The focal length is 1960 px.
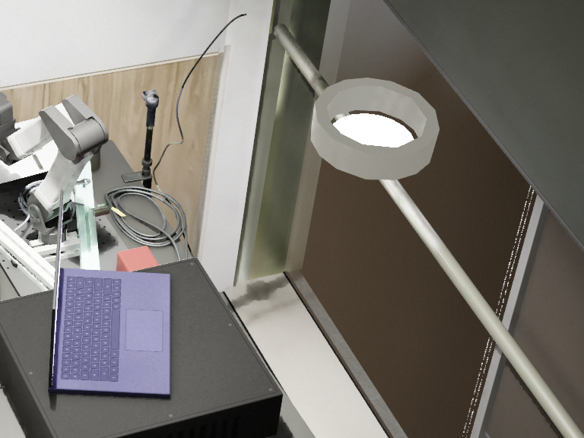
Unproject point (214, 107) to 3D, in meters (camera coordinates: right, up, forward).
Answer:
(-0.206, 0.298, 5.234)

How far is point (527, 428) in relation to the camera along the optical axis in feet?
15.11

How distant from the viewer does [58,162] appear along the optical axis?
412.9 cm

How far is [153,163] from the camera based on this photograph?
5.27m

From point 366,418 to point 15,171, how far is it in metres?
1.43

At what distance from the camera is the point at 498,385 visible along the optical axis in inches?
184.64

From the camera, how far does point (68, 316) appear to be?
4000 millimetres

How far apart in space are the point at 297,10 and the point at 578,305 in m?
1.30

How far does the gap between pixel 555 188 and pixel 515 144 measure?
0.17 meters

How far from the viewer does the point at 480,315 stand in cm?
442.7

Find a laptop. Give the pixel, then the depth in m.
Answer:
(126, 327), 3.996 m

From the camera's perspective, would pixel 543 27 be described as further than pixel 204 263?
No

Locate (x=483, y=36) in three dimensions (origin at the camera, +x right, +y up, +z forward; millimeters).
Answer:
(411, 391, 4204)

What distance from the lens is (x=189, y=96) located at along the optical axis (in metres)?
5.17

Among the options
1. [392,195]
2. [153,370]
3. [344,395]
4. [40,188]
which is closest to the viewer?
[153,370]

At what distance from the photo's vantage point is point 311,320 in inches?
223.77

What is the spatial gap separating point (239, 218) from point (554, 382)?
138.8cm
